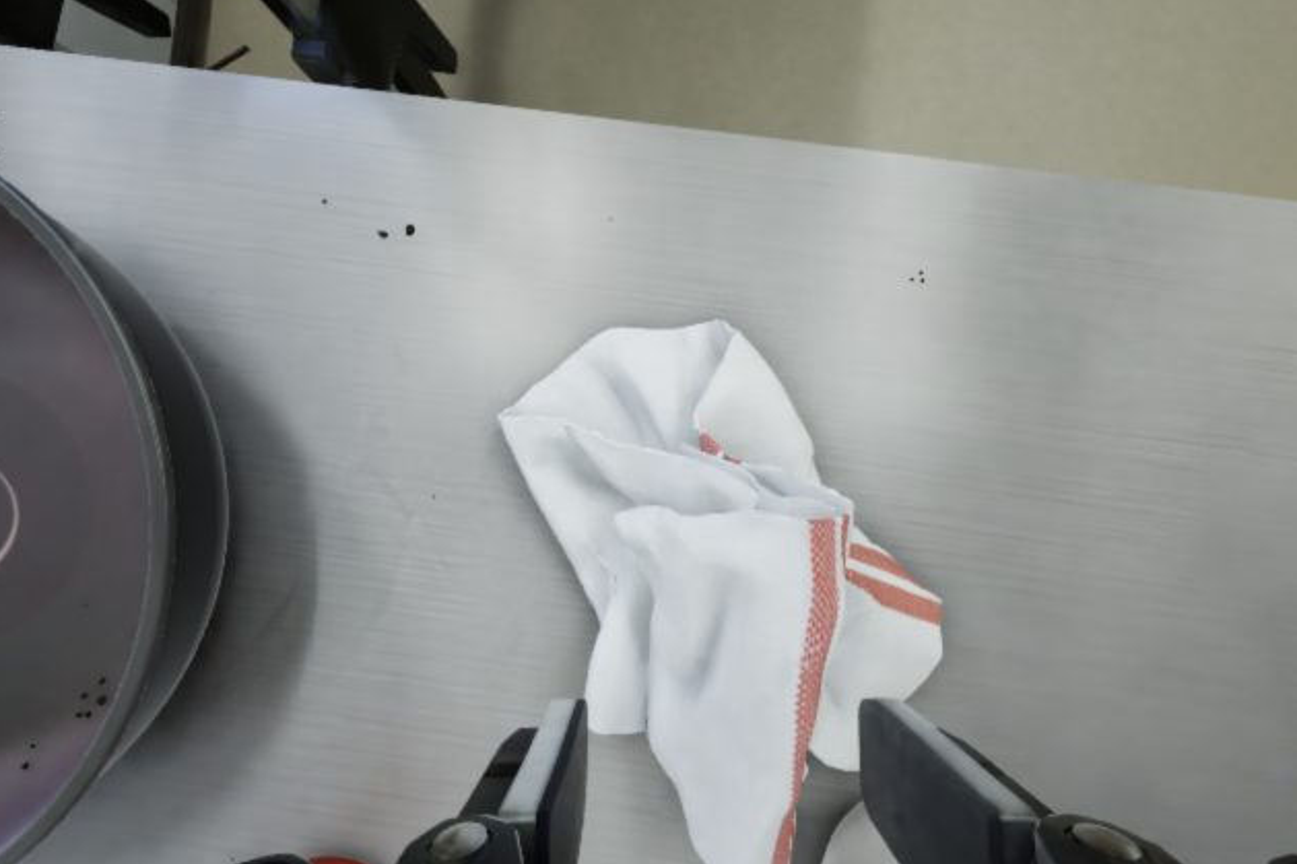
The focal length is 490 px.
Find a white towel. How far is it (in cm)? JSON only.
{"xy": [724, 596], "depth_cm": 15.4}
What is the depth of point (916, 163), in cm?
22.4
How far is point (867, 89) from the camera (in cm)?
112.9
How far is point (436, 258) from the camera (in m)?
0.23
